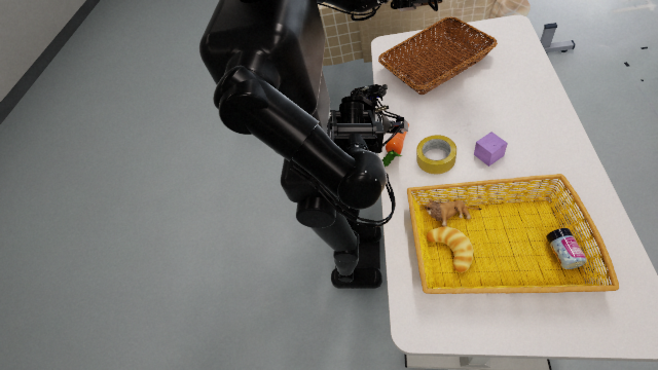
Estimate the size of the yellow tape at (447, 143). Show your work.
True size: about 12.1 cm
Opposite edges: (436, 134), (436, 174)
Size in pixels = 174 - 134 = 40 px
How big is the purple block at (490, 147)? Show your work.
True size: about 7.9 cm
Opposite edges: (481, 160), (499, 136)
Size in pixels = sqrt((499 - 481)^2 + (160 - 136)^2) = 30 px
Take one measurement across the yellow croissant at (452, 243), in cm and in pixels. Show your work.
True size: about 11.3 cm
Opposite edges: (438, 228), (471, 264)
Size in pixels = sqrt((471 - 438)^2 + (264 - 228)^2) = 49 px
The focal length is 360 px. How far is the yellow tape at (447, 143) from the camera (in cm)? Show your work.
Depth = focal length * true size / size in pixels = 360 * 12.1 / 40 = 108.9 cm
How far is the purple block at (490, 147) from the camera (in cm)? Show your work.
Depth = focal length * true size / size in pixels = 360 * 7.9 / 30 = 94.8 cm
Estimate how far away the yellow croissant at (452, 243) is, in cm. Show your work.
Depth = focal length * true size / size in pixels = 360 * 11.3 / 49 = 83.0 cm
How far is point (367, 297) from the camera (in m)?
1.64
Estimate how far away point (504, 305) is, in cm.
81.1
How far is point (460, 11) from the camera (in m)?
1.64
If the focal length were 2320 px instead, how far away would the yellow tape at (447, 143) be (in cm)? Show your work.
Depth = focal length * true size / size in pixels = 2320 * 12.1 / 40 = 701.8 cm
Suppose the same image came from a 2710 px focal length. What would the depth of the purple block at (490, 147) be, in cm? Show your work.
Depth = focal length * true size / size in pixels = 2710 * 7.9 / 30 = 713.6 cm
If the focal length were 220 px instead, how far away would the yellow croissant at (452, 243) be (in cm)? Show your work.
Depth = focal length * true size / size in pixels = 220 * 11.3 / 49 = 50.7 cm
